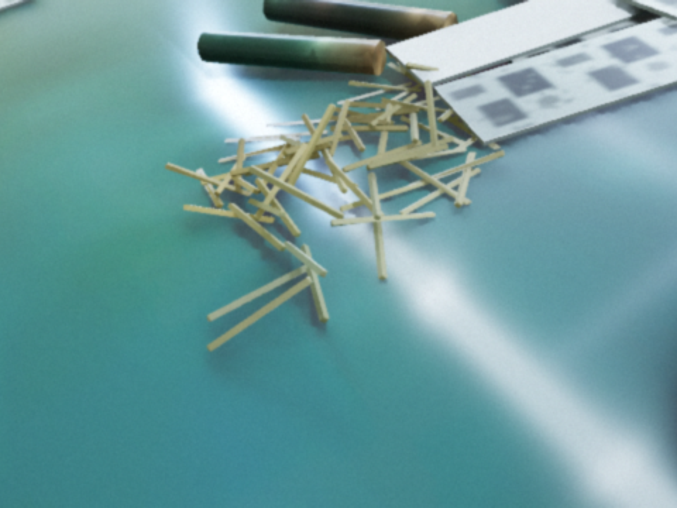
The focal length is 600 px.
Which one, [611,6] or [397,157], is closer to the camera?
[397,157]

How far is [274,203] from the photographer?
0.488 feet

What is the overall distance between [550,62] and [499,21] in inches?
1.35

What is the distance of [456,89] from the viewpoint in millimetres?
177

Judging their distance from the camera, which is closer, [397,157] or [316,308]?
[316,308]

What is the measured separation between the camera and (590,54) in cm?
18.2

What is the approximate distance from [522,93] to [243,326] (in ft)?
0.351

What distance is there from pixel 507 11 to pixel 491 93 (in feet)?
0.179

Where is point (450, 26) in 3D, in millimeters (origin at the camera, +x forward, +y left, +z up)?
(208, -38, 77)

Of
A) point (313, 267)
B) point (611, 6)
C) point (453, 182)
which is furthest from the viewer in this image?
point (611, 6)

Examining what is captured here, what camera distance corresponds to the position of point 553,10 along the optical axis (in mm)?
207

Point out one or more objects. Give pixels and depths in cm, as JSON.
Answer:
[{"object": "thin yellowish sticks", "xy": [298, 151], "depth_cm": 15.3}, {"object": "white patterned strip", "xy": [502, 95], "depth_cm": 17.2}]

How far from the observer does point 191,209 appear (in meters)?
0.153

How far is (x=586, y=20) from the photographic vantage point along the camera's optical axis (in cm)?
19.9

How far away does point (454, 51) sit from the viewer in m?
0.195

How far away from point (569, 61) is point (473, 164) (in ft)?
0.180

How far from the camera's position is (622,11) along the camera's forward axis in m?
0.200

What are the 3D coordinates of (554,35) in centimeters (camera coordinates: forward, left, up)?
(19.5, -6.8, 6.8)
